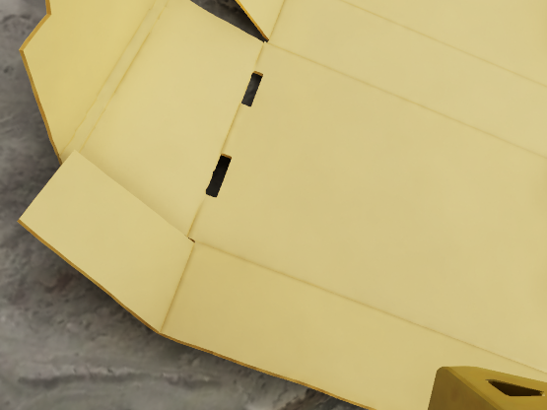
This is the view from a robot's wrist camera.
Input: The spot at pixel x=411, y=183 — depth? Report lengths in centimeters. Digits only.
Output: 21
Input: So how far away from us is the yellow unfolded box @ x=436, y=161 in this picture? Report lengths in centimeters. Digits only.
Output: 22
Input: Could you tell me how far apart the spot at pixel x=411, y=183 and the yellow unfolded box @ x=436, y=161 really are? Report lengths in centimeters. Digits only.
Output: 2
